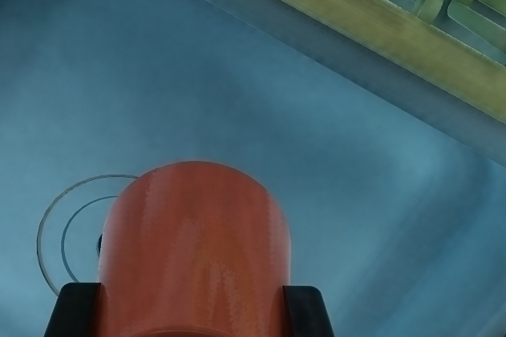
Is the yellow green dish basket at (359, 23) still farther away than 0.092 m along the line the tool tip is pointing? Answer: No
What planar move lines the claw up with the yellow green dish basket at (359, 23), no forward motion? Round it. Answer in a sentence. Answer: It needs 0.04 m right and 0.05 m up.
